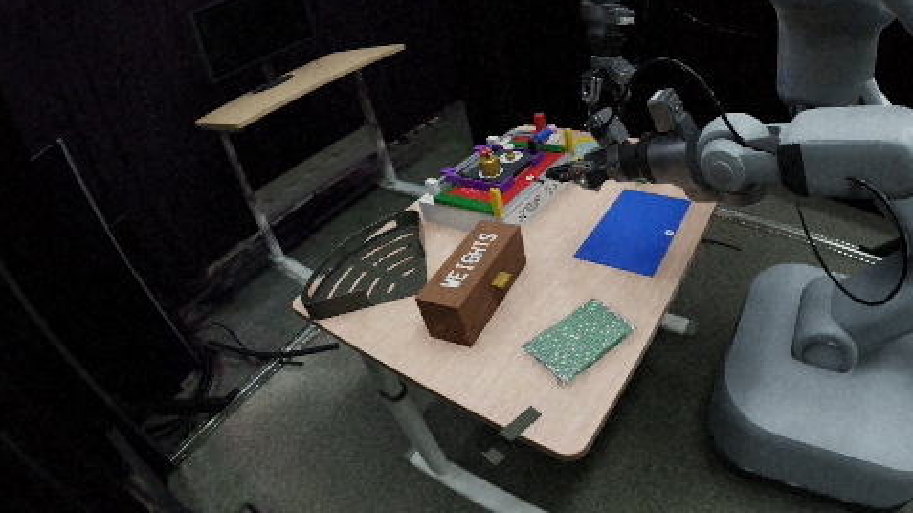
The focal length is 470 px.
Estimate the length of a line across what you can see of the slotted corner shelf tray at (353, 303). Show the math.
Physical span ≈ 22.4 cm
Edge pixels: (308, 280), (424, 248)
Span in the image = √((424 - 308)² + (280 - 248)²) = 120 px
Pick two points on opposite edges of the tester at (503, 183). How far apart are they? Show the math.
Physical span ≈ 32.2 cm
Edge pixels: (444, 225), (572, 135)
Span in the image = √((572 - 444)² + (225 - 135)²) = 156 px
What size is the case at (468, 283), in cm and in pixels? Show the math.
Physical span ≈ 21.0 cm
Edge pixels: (433, 336), (508, 224)
Span in the image = √((508 - 433)² + (336 - 224)²) = 135 px
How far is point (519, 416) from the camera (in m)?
0.543
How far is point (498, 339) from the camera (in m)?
0.652
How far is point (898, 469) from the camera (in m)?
0.627
